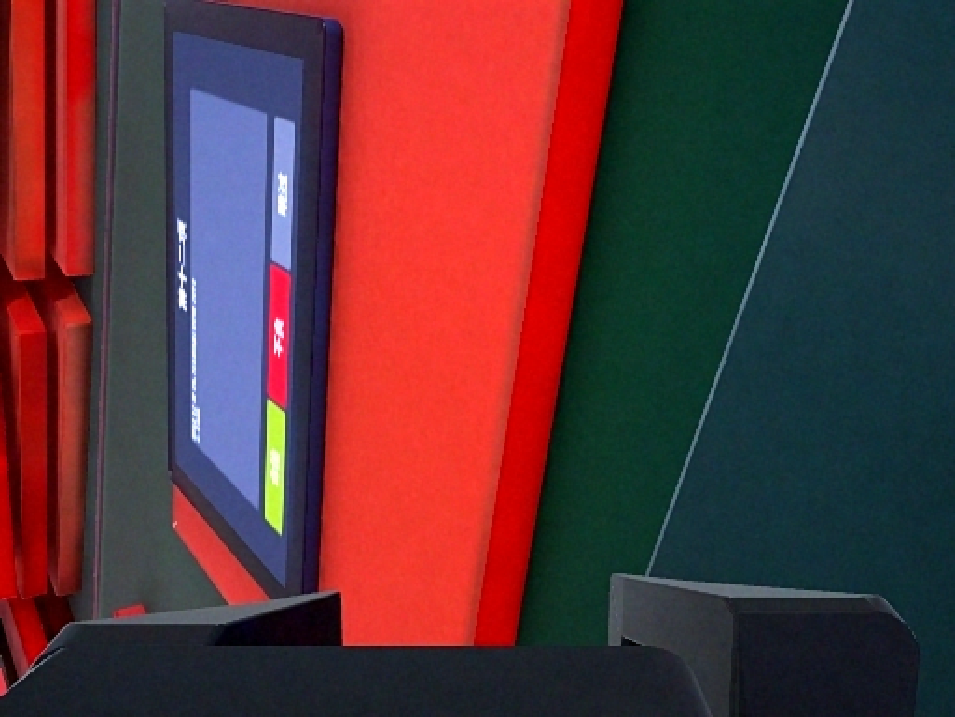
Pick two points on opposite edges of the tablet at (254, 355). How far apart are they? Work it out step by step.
Physical size: about 24.6 cm
Opposite edges: (254, 7), (254, 580)
Apparent size = 580 - 7 = 573 px
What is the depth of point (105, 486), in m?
0.781
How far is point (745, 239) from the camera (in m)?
0.249
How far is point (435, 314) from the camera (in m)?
0.328
